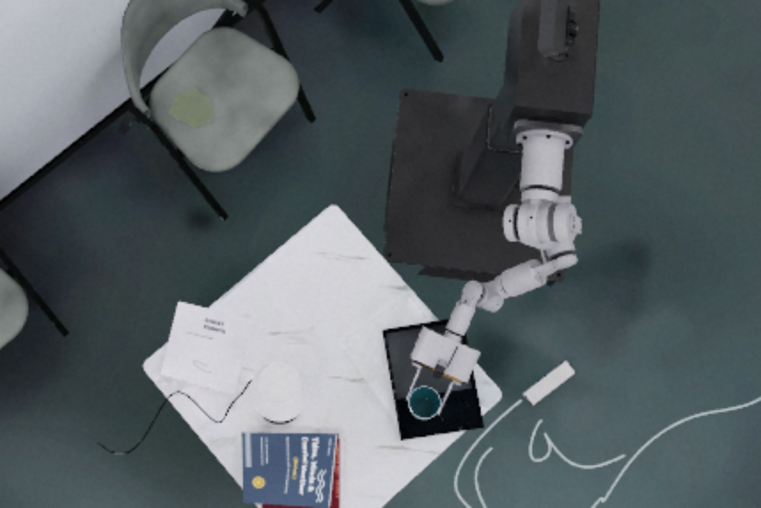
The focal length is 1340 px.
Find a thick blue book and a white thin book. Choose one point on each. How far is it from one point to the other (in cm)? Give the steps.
Thick blue book: at (277, 482), depth: about 349.9 cm
White thin book: at (219, 350), depth: about 365.9 cm
Offset across the image: about 36.2 cm
Depth offset = 365.9 - 349.9 = 16.0 cm
Distance = sqrt(offset across the image^2 + depth offset^2) = sqrt(36.2^2 + 16.0^2) = 39.6 cm
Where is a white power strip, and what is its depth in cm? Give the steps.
Position in the image: (538, 389)
Edge pixels: (527, 400), (570, 366)
Size in the image = sqrt((570 - 527)^2 + (400 - 366)^2) = 55 px
Real size: about 18.4 cm
Distance from the camera = focal length * real size / size in the image = 1340 * 18.4 / 55 = 448.3 cm
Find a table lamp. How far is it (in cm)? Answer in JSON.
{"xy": [282, 400], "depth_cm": 325.8}
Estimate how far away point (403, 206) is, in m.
4.237
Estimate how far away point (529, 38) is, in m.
3.086
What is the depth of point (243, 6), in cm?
413.8
